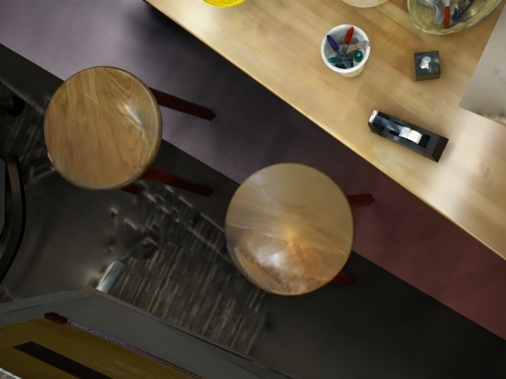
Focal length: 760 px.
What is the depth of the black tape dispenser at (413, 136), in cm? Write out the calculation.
Real size: about 15.6 cm
Edge pixels: (370, 117), (443, 150)
Size in the image = sqrt((443 - 370)^2 + (150 - 117)^2) = 80 px
Depth = focal length * real size / size in the image = 760 * 15.6 / 80 = 148.2 cm
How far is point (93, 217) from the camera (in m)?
2.67
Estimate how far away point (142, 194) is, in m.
2.64
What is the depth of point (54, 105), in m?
2.01
